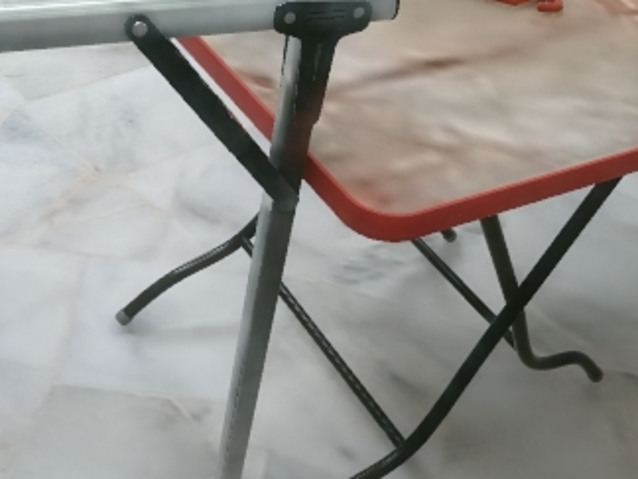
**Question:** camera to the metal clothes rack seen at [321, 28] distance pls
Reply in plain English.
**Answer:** I'd estimate 51.8 cm.

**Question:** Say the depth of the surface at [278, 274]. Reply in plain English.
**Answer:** Roughly 63.9 cm from the viewpoint.

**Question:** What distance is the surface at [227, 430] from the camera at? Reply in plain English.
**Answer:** Roughly 74.8 cm.

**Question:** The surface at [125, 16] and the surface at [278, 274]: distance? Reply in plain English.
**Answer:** Around 22.8 cm, point to point.

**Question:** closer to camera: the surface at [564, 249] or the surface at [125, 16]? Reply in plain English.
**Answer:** the surface at [125, 16]

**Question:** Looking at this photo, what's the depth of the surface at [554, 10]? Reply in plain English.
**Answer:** 79.4 cm, roughly.

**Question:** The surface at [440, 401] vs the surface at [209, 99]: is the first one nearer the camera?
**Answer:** No.

